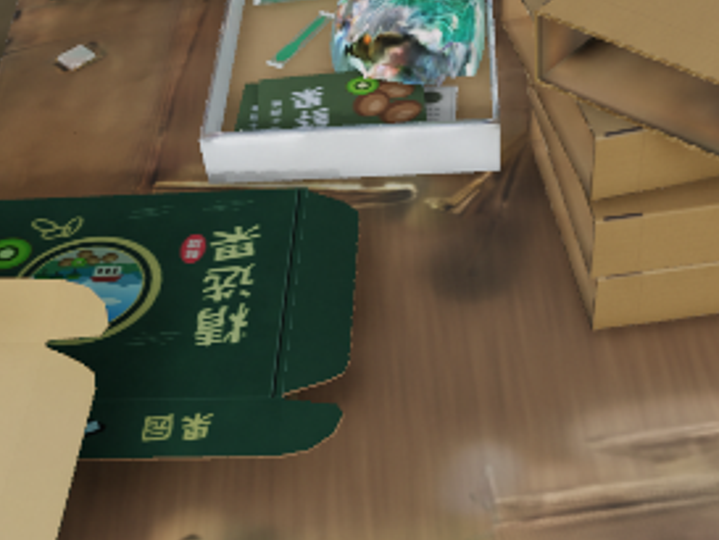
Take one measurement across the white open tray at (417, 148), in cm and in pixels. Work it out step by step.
Real size ≈ 36.2 cm
Edges: (216, 60), (495, 45)
Apparent size = √((495 − 216)² + (60 − 45)²) = 279 px
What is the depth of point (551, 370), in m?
1.17
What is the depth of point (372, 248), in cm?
131.1
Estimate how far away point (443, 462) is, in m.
1.11
